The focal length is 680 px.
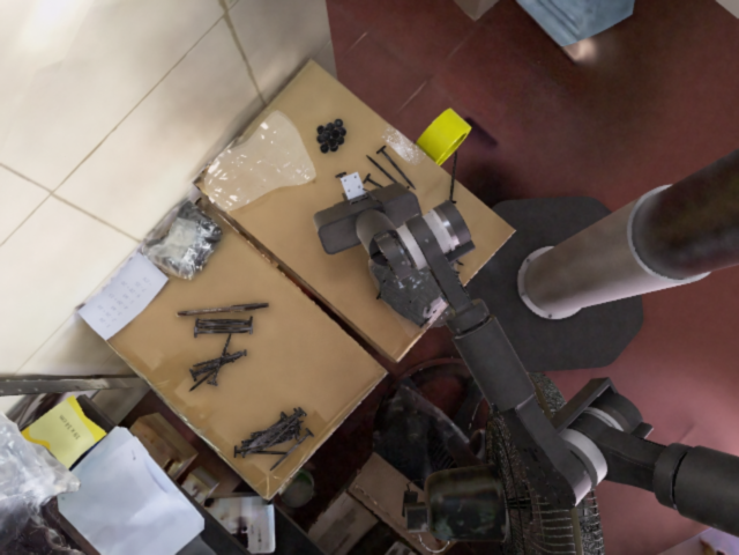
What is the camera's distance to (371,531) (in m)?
1.75

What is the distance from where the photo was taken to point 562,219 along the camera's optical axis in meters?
2.02

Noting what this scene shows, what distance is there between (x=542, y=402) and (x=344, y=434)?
2.984 ft

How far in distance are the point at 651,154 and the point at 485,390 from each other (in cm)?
155.2

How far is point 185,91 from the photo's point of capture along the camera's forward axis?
90.9cm

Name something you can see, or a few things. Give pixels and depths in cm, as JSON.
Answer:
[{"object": "white handwritten note", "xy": [119, 294], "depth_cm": 114.0}, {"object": "carton", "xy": [296, 335], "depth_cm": 114.2}, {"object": "empty clear plastic bag", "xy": [254, 163], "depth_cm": 109.8}]

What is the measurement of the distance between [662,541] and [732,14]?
162.4 centimetres

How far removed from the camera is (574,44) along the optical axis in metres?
2.13

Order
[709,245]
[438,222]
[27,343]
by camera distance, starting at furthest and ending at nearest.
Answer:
1. [27,343]
2. [709,245]
3. [438,222]

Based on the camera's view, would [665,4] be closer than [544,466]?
No

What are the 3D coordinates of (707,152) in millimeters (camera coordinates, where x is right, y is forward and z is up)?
(1037, 2098, 384)

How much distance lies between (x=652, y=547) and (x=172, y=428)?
54.55 inches

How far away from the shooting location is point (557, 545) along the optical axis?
1072mm

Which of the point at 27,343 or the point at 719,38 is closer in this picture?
the point at 27,343

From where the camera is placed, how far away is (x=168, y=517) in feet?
3.90

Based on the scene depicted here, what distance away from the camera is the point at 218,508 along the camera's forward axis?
4.982 feet

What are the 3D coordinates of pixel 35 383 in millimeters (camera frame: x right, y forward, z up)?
(-541, 1106, -171)

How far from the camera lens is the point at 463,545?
189.8cm
